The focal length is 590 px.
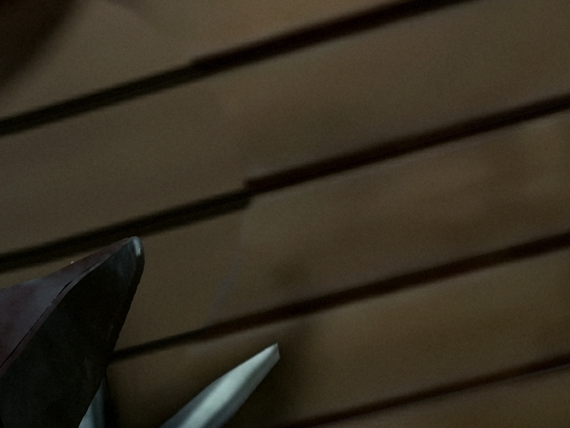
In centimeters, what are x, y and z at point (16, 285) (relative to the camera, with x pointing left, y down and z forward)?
(4.4, 1.2, 10.0)

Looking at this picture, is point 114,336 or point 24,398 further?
point 114,336

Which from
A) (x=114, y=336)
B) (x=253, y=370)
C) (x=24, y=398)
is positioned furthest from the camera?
(x=253, y=370)

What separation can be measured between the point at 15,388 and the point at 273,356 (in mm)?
200

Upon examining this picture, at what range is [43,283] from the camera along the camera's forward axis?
10.0cm

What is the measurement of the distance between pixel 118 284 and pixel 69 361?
0.024 m

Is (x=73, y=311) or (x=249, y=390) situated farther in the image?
(x=249, y=390)

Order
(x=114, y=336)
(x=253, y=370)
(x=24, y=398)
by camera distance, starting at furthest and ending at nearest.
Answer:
(x=253, y=370)
(x=114, y=336)
(x=24, y=398)

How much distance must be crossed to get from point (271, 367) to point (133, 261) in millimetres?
162

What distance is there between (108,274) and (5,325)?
26 mm

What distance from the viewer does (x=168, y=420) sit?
28.2 cm

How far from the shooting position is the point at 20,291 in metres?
0.097

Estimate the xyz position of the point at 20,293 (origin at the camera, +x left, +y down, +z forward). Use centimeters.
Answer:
(4.2, 1.3, 9.6)

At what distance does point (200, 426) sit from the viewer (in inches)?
11.07

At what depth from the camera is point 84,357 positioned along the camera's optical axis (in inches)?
3.95

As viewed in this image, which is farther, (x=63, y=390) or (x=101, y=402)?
(x=101, y=402)

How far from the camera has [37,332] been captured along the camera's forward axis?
85 millimetres

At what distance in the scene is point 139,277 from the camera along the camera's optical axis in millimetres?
129

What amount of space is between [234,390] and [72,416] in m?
0.189

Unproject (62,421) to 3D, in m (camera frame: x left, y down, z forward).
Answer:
(0.033, 0.031, 0.091)

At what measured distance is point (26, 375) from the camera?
8.2 centimetres

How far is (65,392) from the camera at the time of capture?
93 mm
